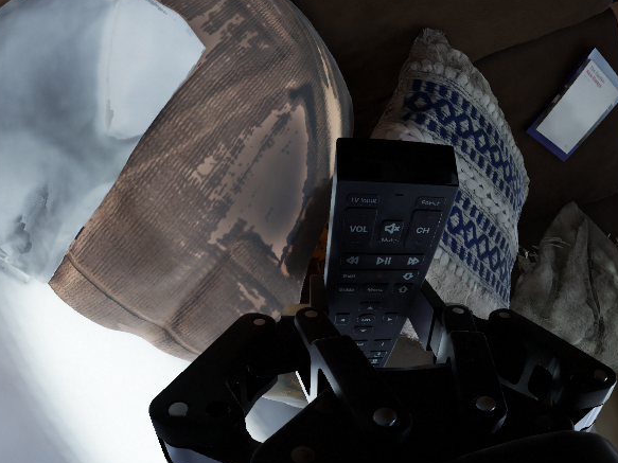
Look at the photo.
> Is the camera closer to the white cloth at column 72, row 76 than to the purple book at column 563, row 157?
yes
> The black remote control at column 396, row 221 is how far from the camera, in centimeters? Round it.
12 cm
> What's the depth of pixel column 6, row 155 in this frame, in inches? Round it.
7 in
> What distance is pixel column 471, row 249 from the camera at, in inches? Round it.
18 in
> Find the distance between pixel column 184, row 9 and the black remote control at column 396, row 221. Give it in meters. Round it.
0.27 m
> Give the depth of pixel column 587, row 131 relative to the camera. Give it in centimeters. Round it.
53 cm
